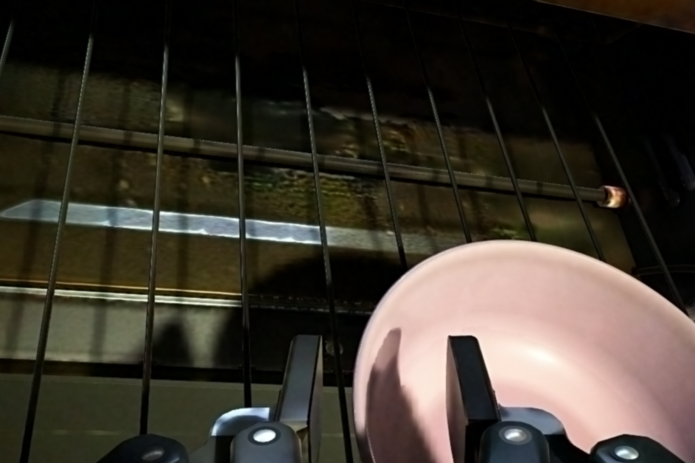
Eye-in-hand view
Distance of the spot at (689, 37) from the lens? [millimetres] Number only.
375
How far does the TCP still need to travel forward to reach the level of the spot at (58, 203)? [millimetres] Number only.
143
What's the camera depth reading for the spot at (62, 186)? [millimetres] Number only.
328
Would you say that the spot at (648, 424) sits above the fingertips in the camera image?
no
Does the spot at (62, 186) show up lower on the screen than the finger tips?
no
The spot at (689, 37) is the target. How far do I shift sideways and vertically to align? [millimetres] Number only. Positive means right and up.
[+149, +53]
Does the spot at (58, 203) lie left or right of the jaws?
left
